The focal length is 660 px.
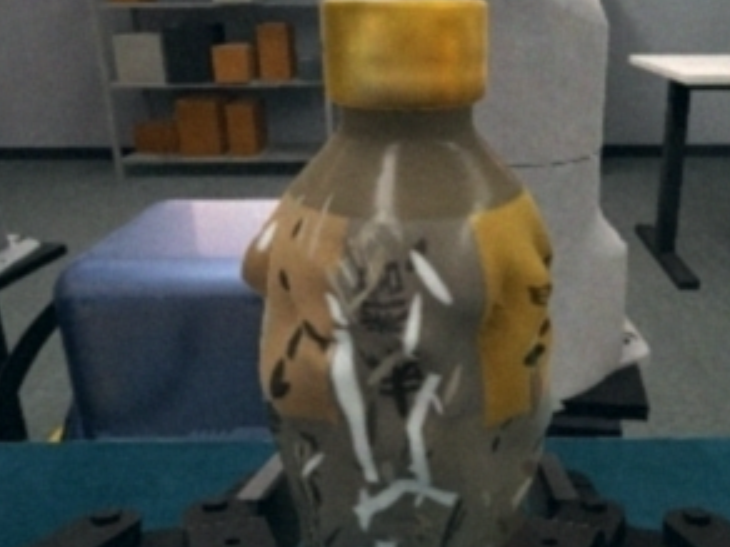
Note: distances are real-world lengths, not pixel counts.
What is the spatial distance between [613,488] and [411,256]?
10.12 inches

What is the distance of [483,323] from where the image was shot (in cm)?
11.9

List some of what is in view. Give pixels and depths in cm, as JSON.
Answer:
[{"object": "plastic drink bottle", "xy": [388, 358], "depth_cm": 11.6}]

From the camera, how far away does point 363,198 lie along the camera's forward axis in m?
0.12

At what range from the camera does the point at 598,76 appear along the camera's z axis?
1.081ft

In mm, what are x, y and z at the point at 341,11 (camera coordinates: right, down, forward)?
(-4, -45, 111)

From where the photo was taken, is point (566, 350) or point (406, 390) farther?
point (566, 350)

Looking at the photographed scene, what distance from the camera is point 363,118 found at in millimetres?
118

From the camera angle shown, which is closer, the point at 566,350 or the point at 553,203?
the point at 553,203

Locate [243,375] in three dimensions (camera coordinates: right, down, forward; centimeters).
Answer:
(-9.2, 7.9, 55.5)

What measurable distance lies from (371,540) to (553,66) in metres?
0.25

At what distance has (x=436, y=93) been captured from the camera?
0.11m

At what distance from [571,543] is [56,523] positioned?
29.4 cm

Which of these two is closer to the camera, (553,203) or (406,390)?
(406,390)

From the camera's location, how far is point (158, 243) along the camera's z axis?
584mm

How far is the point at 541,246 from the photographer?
0.420ft

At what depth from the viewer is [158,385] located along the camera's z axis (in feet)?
1.86
